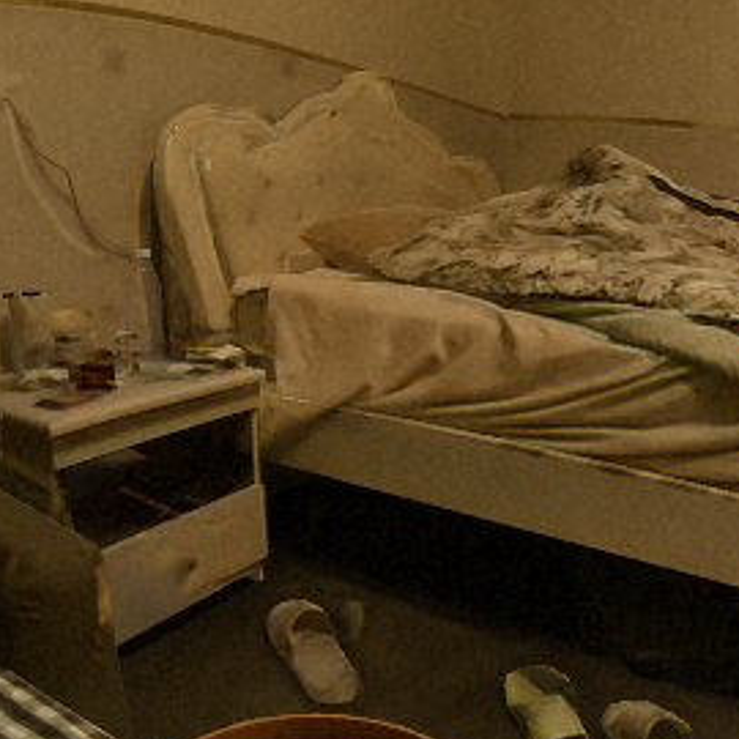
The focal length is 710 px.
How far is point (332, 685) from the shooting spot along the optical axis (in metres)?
0.986

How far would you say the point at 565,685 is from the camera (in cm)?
92.6

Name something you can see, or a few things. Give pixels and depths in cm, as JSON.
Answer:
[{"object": "green slipper", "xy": [543, 691], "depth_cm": 92.3}]

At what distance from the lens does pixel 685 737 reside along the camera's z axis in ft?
2.685

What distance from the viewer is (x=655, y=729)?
81.2 centimetres
